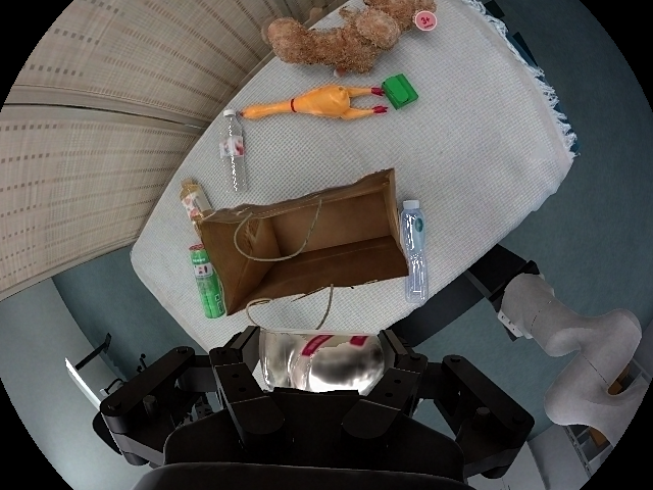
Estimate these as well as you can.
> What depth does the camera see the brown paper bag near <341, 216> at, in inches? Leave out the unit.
21.8
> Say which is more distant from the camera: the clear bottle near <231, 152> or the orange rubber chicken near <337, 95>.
clear bottle
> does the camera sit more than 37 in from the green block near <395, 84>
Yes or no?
no
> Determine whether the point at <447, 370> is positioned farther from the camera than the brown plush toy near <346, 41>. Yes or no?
no
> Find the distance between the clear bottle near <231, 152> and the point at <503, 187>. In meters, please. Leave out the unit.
0.656
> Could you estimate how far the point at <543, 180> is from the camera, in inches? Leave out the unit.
17.6
